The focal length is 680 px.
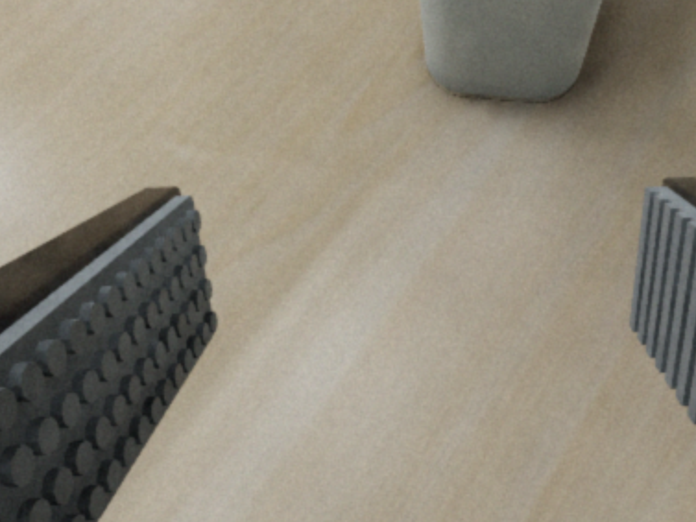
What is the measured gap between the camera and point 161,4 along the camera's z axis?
356 mm

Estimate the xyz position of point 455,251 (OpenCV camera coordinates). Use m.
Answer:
(0.043, -0.003, 0.266)

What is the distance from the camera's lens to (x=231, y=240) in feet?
0.924

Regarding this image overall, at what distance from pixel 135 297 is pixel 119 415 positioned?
0.046 feet

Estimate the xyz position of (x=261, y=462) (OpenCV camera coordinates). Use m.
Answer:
(-0.029, 0.069, 0.234)

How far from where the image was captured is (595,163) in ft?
0.913

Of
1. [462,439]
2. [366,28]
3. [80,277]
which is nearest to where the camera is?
[80,277]

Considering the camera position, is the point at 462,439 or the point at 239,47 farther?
the point at 239,47

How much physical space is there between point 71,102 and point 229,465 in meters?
0.188

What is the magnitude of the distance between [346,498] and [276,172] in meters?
0.140

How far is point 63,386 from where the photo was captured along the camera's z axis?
0.209ft

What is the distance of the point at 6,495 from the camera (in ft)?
0.179

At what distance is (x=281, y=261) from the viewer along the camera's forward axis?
0.274 meters

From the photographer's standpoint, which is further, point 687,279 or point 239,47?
point 239,47

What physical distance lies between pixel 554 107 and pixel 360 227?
103 millimetres

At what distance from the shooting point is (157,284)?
3.39 inches

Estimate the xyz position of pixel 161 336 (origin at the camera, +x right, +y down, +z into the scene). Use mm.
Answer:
(-22, 9, 85)

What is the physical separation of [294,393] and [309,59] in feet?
0.531

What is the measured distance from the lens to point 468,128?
0.296 meters

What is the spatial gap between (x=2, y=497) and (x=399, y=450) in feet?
0.613

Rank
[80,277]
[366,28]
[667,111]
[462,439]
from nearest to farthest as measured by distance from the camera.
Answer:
[80,277], [462,439], [667,111], [366,28]

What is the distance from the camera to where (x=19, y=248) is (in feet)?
0.959

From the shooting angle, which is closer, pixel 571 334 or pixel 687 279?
pixel 687 279
